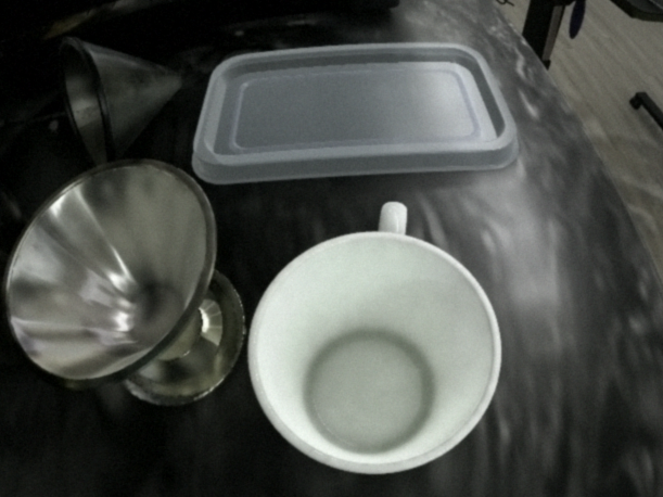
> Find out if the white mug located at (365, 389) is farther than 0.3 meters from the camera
no
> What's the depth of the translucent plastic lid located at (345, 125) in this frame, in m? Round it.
~0.29 meters
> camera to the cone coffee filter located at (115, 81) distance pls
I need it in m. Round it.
~0.23 meters
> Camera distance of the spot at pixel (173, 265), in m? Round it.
~0.20 meters
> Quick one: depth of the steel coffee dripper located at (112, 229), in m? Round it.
~0.19 meters
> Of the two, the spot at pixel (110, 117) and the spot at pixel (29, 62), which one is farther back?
the spot at pixel (29, 62)
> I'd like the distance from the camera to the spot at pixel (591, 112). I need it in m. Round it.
~1.51 meters
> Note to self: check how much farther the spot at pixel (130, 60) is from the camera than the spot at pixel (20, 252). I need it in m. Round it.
~0.09 meters
